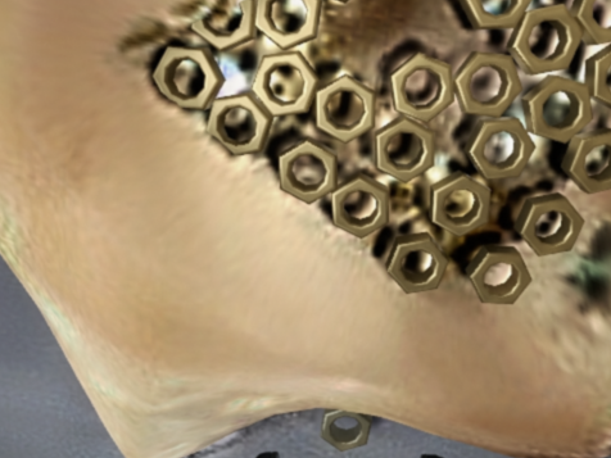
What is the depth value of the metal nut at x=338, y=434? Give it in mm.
95
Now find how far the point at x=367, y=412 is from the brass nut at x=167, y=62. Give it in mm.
57
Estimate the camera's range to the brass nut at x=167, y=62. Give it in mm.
74
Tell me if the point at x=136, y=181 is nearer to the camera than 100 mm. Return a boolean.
True
